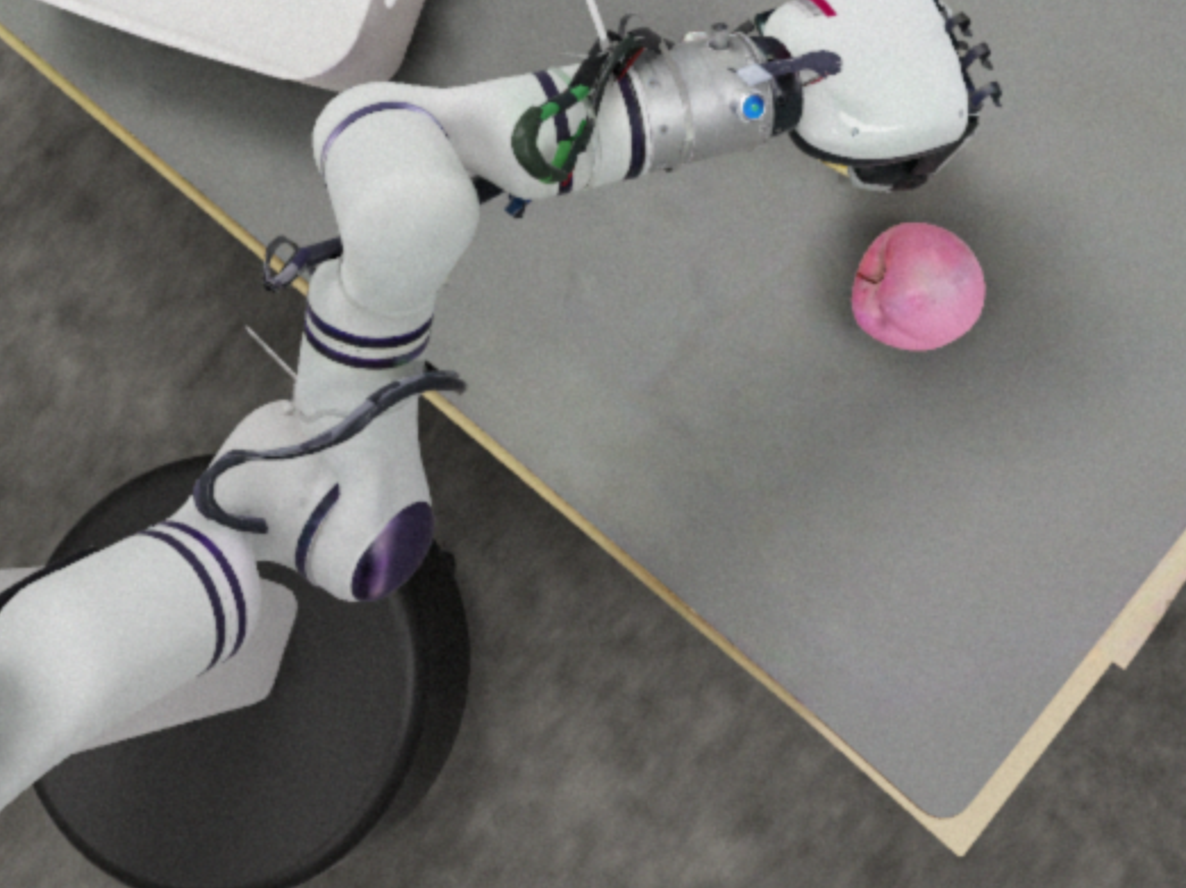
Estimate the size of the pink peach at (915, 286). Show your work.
Actual size ≈ 7.7 cm
Edge pixels: (854, 286), (983, 286)
Size in the image = 983 - 854 = 129 px
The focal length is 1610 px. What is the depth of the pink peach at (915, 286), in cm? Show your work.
Depth = focal length × actual size / size in the image = 1610 × 7.7 / 129 = 96.1 cm
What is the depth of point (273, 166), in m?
1.085
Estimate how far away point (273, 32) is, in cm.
109.7
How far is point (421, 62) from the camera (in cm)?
108.1
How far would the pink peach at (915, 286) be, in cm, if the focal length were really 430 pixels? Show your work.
Depth = focal length × actual size / size in the image = 430 × 7.7 / 129 = 25.7 cm
